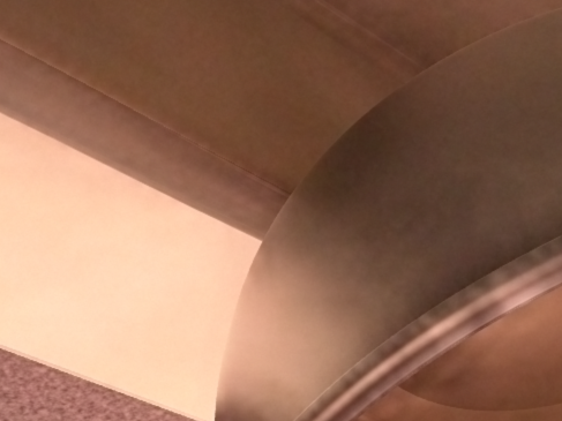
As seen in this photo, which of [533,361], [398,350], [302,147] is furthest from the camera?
[302,147]

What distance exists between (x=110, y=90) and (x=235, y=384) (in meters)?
0.060

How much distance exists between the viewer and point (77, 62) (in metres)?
0.151

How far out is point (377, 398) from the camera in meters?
0.083

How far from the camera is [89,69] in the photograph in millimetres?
152

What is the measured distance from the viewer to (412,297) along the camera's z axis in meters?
0.088

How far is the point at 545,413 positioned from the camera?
0.172 metres

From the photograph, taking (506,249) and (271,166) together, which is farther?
(271,166)

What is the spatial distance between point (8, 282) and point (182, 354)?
0.039m

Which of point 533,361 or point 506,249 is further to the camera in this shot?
point 533,361

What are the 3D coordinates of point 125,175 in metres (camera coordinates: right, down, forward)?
(-0.026, -0.006, 0.168)

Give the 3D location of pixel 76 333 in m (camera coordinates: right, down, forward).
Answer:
(-0.038, 0.023, 0.190)

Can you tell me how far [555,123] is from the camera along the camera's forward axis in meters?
0.092

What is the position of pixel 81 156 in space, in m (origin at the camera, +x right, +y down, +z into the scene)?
(-0.032, -0.009, 0.164)

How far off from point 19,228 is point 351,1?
0.317 ft

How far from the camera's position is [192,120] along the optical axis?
0.533ft

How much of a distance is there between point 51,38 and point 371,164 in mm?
65

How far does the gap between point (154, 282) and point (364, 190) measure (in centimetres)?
9.0

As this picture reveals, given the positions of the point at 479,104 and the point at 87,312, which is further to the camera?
the point at 87,312

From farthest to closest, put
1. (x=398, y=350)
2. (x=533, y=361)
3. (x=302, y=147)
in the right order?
(x=302, y=147) → (x=533, y=361) → (x=398, y=350)

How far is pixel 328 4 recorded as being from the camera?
0.749ft

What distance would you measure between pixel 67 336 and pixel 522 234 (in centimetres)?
12.3

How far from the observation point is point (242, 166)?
0.546ft
